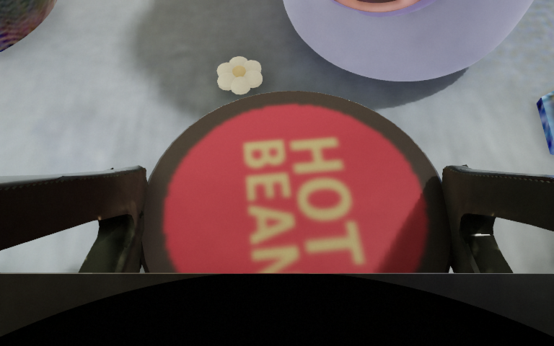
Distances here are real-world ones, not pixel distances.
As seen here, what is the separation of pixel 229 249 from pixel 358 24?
93mm

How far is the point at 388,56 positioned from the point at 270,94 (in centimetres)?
5.9

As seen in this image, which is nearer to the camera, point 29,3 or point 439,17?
point 439,17

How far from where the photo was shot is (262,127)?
0.106 metres

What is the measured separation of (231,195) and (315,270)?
0.084 ft

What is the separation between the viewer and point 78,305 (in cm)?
1.6

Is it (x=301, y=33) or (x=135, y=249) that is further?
(x=301, y=33)

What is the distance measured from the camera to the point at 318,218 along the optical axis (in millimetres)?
92

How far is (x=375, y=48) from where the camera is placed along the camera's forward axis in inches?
5.75

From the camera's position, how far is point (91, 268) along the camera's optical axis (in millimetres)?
80

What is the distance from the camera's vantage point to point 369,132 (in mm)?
105

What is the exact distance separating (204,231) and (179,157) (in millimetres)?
21

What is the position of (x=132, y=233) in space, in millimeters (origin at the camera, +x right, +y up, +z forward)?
(-30, -13, 86)

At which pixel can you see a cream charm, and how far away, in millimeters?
[251,76], 170 millimeters

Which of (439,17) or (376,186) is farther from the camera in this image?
(439,17)

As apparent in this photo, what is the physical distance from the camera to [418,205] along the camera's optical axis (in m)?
0.093

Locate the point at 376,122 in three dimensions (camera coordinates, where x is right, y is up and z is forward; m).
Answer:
(0.026, 0.013, 0.107)

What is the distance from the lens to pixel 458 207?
8.6 cm
